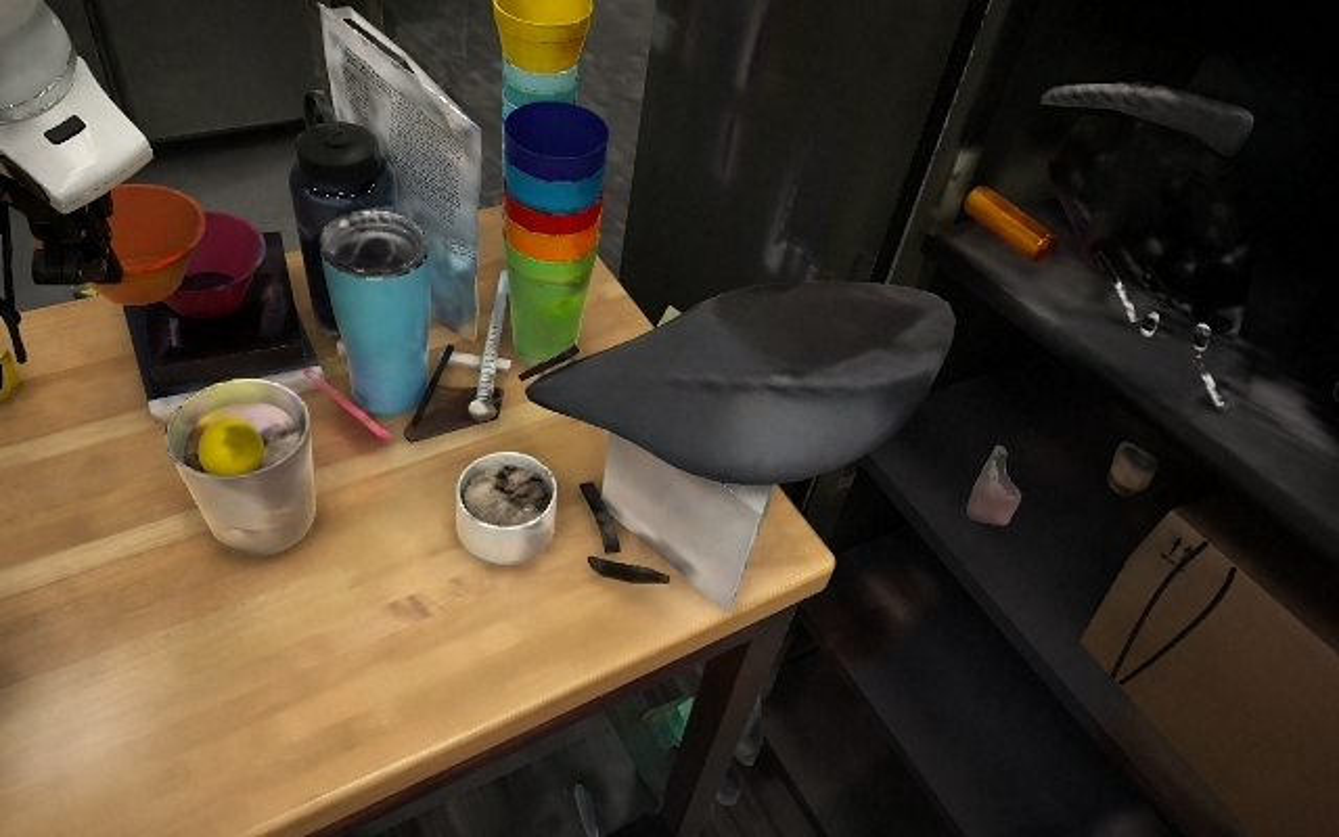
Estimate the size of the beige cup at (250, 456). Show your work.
True size ~ 14.3 cm
Endpoints: (215, 385), (294, 543)
Apparent size = sqrt((294 - 215)**2 + (543 - 385)**2) = 177 px
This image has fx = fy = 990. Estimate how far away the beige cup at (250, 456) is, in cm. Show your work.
Depth = focal length * true size / apparent size = 990 * 14.3 / 177 = 80.0 cm
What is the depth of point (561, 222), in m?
0.86
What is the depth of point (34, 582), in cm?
77.6
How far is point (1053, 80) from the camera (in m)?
1.09
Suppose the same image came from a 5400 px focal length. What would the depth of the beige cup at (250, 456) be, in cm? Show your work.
Depth = focal length * true size / apparent size = 5400 * 14.3 / 177 = 436.3 cm
